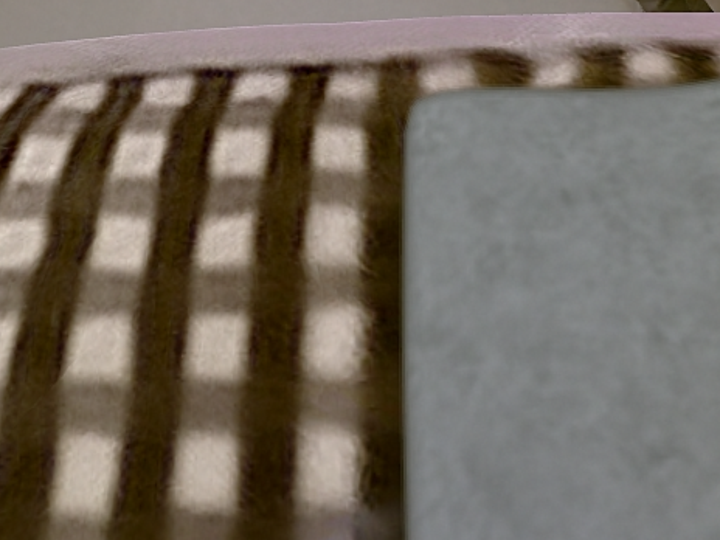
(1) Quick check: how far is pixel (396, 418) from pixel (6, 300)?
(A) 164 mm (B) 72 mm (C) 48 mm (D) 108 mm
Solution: (D)
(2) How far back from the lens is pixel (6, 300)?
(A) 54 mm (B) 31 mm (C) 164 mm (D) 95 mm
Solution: (C)
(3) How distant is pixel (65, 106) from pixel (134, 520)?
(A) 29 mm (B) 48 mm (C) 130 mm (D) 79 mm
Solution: (C)
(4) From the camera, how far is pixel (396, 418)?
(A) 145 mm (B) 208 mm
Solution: (A)
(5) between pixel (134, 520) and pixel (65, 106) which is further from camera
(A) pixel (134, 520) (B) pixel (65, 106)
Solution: (B)
